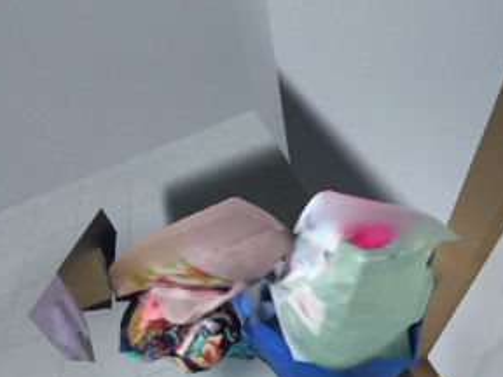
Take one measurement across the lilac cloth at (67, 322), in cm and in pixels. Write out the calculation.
Physical size ≈ 16.9 cm
Endpoints: (47, 337), (81, 314)
Size in pixels = sqrt((81 - 47)^2 + (337 - 314)^2) = 41 px
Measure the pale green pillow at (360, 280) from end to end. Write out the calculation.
Physical size ≈ 25.5 cm
Endpoints: (342, 336), (387, 202)
Size in pixels = sqrt((387 - 342)^2 + (336 - 202)^2) = 141 px
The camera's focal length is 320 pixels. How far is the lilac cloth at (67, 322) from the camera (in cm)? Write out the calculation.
Depth = focal length * physical size / size in pixels = 320 * 16.9 / 41 = 131.9 cm
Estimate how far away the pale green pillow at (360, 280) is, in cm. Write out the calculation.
Depth = focal length * physical size / size in pixels = 320 * 25.5 / 141 = 57.9 cm
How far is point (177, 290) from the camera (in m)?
0.891
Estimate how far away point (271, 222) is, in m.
0.557
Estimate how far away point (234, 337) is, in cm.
97.2
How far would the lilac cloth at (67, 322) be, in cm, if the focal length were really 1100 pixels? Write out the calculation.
Depth = focal length * physical size / size in pixels = 1100 * 16.9 / 41 = 453.4 cm
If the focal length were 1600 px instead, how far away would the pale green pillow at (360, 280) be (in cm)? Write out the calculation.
Depth = focal length * physical size / size in pixels = 1600 * 25.5 / 141 = 289.4 cm
